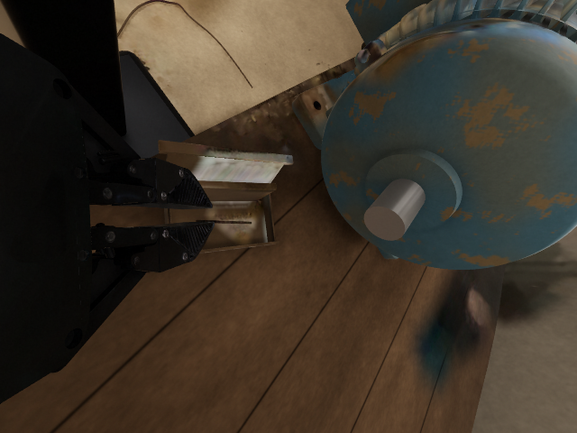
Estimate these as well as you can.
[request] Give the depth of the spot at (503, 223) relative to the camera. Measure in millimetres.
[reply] approx. 208 millimetres
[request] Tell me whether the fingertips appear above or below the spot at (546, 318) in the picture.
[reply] above
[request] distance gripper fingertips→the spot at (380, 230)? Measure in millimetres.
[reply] approx. 165 millimetres
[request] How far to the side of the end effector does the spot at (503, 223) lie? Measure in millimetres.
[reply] right: 265 millimetres
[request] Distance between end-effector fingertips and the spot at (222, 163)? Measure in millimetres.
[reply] approx. 78 millimetres
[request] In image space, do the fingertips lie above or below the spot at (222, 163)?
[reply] below
